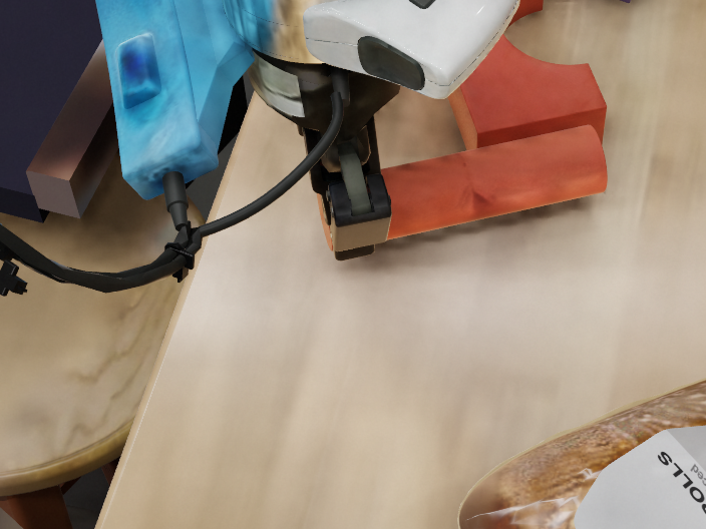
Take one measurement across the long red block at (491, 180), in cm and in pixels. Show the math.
Actual size ≈ 3.7 cm
Edge pixels: (485, 147), (499, 215)
Apparent size = √((499 − 485)² + (215 − 147)²) = 69 px
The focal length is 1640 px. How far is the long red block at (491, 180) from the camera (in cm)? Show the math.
Distance = focal length × actual size / apparent size = 1640 × 3.7 / 69 = 87.9 cm
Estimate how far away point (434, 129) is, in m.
0.946
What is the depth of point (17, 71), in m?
1.147
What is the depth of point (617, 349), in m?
0.849
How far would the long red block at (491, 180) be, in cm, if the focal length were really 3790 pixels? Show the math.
Distance = focal length × actual size / apparent size = 3790 × 3.7 / 69 = 203.2 cm
